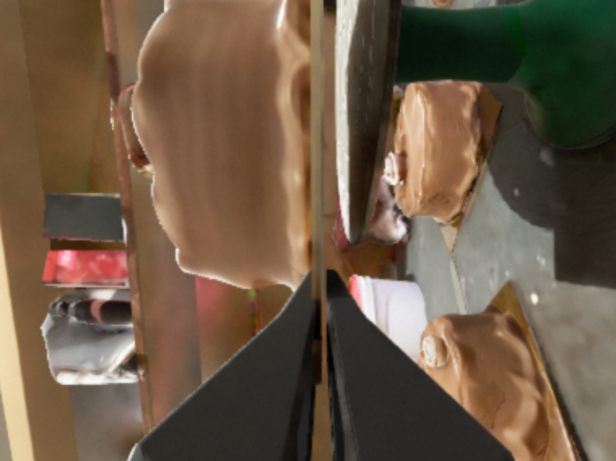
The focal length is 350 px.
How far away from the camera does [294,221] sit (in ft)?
0.374

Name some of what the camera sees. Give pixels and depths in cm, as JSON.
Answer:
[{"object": "chocolate cake", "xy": [254, 155], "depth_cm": 11.3}, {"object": "red container", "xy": [60, 275], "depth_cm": 61.6}, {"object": "cake stand", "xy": [566, 54], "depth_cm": 21.7}, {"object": "dark grey box", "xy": [91, 213], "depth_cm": 61.8}]

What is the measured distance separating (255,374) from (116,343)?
732 millimetres

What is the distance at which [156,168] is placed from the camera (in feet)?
0.393

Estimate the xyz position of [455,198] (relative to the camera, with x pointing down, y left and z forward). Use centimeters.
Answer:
(-4.1, -18.9, 44.6)

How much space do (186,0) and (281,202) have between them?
0.269 feet

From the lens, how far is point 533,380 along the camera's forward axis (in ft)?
0.937

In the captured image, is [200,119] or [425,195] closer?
[200,119]

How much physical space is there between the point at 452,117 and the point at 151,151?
386mm

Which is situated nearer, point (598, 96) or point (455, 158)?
point (598, 96)

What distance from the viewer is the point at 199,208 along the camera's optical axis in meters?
0.121

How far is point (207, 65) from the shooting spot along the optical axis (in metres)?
0.113

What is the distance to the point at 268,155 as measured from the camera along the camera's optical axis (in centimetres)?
11.3

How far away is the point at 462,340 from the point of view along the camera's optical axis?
12.62 inches

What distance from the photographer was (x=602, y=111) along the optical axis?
219 mm

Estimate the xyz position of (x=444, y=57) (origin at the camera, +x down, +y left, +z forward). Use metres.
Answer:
(-0.112, -0.088, 0.228)

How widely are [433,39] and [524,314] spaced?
0.247m
